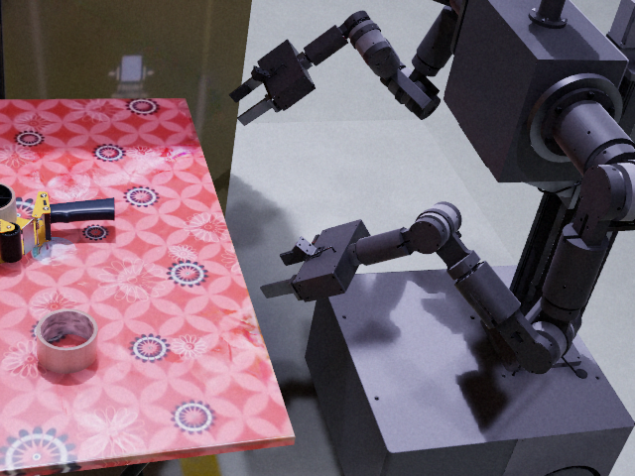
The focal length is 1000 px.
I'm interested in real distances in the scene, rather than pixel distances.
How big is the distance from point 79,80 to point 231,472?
0.98m

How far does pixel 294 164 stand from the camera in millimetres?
3316

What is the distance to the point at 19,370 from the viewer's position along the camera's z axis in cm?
143.6

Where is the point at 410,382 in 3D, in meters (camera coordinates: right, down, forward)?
(0.200, 0.311, 2.147)

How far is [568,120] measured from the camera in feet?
5.32

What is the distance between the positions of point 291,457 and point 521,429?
0.56 m

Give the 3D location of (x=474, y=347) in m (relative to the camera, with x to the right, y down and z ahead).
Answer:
(0.357, 0.249, 2.265)

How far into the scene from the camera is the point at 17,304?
1539 mm

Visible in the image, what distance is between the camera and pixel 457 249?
5.346 feet

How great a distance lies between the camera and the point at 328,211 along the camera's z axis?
313.6cm

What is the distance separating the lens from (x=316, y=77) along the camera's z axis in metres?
3.80

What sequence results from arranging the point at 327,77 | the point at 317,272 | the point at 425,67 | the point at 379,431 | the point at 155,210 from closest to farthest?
the point at 317,272 → the point at 155,210 → the point at 379,431 → the point at 425,67 → the point at 327,77

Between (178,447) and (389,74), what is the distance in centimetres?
112.0

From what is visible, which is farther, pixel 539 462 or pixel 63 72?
pixel 63 72

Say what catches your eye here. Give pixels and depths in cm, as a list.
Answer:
- beige tape roll (61, 322): 148.8 cm

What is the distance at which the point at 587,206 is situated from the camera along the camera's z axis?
152.6 cm

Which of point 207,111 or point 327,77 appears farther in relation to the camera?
point 327,77

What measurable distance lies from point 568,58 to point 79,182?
0.88 m
